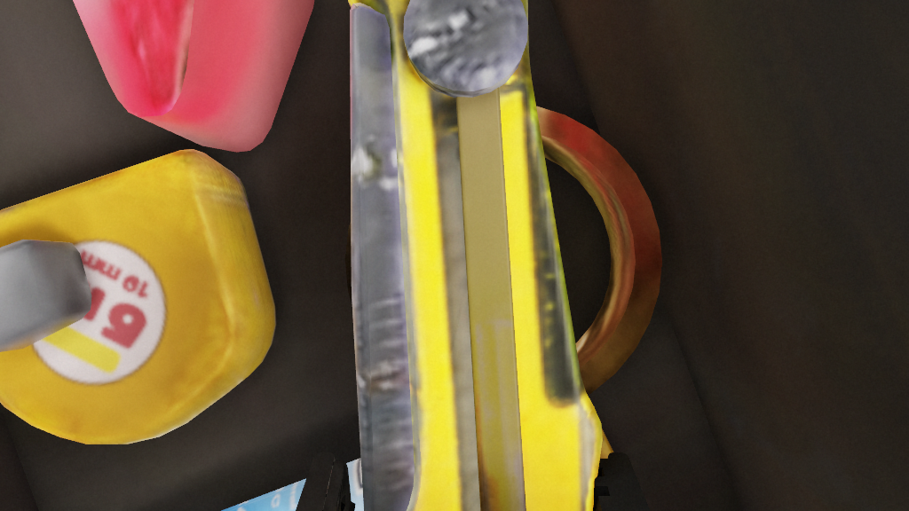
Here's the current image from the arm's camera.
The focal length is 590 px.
<question>gap between jaw tips and the tape roll at pixel (628, 247), in centimeters? Leave out the unit.</question>
<answer>8.0</answer>
